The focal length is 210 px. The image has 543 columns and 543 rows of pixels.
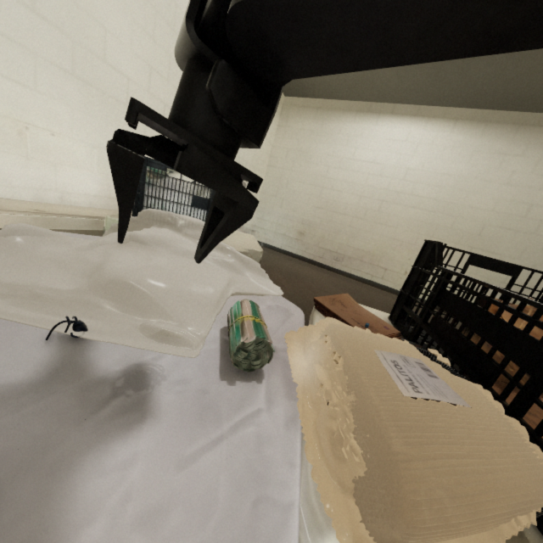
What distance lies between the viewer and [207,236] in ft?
0.74

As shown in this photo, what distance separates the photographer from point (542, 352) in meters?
0.24

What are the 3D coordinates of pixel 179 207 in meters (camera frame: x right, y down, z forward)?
(-0.391, -0.272, 0.905)

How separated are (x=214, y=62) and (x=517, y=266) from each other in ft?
2.55

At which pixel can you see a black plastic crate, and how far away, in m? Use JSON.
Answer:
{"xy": [470, 366], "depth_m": 0.317}

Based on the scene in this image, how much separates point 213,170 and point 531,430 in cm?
40.3

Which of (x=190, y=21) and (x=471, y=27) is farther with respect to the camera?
(x=190, y=21)

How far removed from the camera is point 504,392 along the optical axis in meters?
0.26

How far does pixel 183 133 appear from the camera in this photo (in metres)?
0.14

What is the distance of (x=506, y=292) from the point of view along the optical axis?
0.953ft

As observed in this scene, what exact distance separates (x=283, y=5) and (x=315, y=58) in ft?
0.09

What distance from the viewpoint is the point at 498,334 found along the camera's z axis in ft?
0.95

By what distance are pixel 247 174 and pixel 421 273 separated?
0.54 meters

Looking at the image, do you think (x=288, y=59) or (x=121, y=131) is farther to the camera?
(x=121, y=131)

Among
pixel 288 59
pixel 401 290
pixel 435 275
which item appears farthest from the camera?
pixel 401 290

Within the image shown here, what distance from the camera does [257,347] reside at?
0.26m

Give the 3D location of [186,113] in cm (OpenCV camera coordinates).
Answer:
(-6.0, -11.2, 15.1)

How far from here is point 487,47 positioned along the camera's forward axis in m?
0.08
